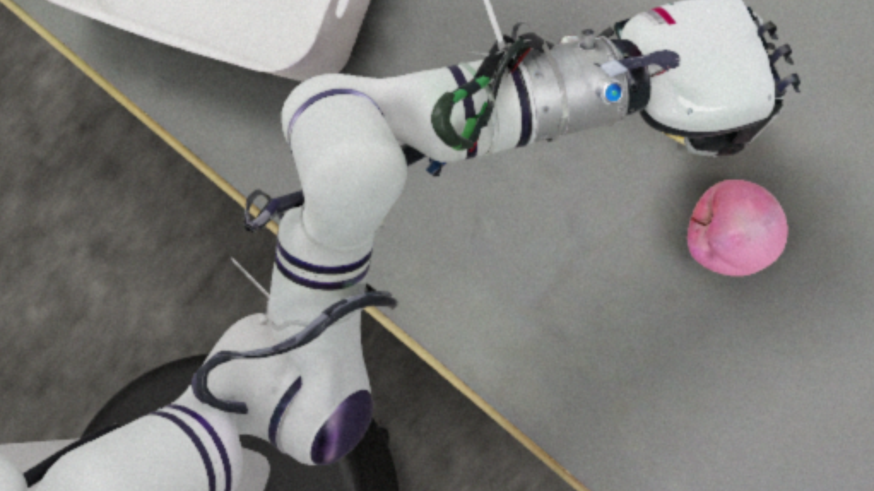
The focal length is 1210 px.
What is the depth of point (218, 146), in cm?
108.9
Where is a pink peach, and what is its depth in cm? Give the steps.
Position in the image: (731, 243)
Opposite edges: (689, 227), (786, 227)
Apparent span = 786 - 689 = 97 px
Real span ≈ 7.7 cm
Distance = focal length × real span / apparent span = 1210 × 7.7 / 97 = 96.1 cm
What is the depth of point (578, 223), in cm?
103.0
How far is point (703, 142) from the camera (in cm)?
82.1
